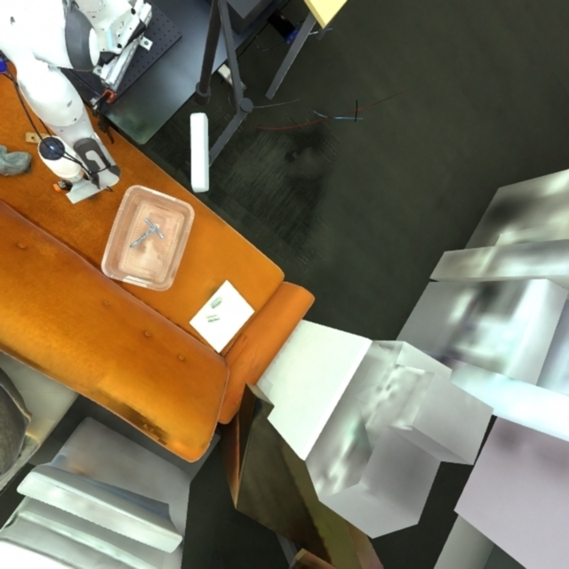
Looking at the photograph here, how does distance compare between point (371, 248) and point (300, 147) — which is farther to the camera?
point (371, 248)

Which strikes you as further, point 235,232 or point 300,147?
point 300,147

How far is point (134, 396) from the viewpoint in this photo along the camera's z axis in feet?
3.365

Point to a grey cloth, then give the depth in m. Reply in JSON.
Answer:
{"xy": [22, 164], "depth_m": 1.206}

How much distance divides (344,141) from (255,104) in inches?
27.81

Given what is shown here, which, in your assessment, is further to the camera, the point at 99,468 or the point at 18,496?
the point at 18,496

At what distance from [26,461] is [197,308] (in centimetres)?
83.8

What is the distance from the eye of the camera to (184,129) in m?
1.878

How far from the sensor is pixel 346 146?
7.520ft

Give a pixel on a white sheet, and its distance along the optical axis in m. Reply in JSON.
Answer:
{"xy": [212, 331], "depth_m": 1.527}

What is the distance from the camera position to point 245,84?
201.3 centimetres

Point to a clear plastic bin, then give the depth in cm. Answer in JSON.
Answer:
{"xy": [158, 258], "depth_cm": 141.8}

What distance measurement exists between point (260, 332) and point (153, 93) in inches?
43.05

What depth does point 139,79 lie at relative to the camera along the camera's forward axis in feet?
3.675

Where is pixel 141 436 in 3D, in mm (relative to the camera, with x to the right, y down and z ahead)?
(-698, 742, 1481)

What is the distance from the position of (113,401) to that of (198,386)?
31.7cm

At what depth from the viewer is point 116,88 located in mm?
1080

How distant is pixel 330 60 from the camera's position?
2238 millimetres

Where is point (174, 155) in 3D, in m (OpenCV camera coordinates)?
(-0.674, -0.794, 1.858)

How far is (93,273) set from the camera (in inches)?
49.51
